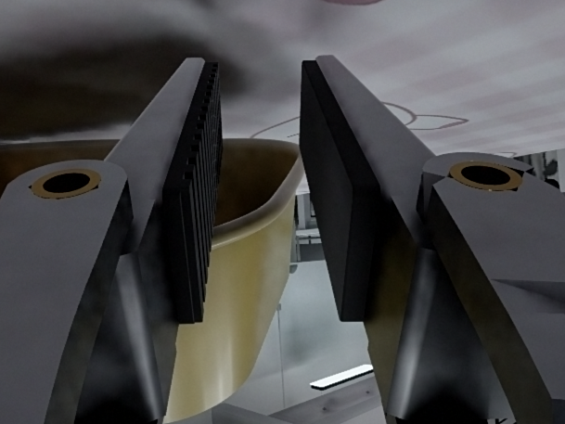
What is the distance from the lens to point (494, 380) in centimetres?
5.0

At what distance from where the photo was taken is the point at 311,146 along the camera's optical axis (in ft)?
0.306

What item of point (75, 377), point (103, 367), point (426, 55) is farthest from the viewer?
point (426, 55)

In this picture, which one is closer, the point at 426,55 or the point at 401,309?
the point at 401,309

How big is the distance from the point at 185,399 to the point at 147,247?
2.71 inches

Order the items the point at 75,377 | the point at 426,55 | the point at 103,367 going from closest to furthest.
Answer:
the point at 75,377 < the point at 103,367 < the point at 426,55

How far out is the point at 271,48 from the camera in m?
0.137

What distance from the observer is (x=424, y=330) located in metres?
0.046

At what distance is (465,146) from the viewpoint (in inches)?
11.91

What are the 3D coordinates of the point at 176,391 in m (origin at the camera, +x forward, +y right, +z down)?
(0.101, -0.023, 0.038)

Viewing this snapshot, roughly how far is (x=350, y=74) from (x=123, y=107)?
4.32 inches

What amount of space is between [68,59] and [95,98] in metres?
0.033

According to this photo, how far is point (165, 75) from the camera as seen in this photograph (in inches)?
5.90

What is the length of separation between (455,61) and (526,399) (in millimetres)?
151

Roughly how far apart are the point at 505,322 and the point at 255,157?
0.159 m

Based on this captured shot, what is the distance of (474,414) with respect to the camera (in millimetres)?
53

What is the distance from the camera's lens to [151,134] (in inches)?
2.60

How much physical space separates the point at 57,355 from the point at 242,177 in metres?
0.165

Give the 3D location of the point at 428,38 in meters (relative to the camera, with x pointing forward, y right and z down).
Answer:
(0.140, 0.040, -0.048)

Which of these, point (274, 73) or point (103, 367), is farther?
point (274, 73)

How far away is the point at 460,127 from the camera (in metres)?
0.252

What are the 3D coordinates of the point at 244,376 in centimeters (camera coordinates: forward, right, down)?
(11.5, -0.9, 4.0)
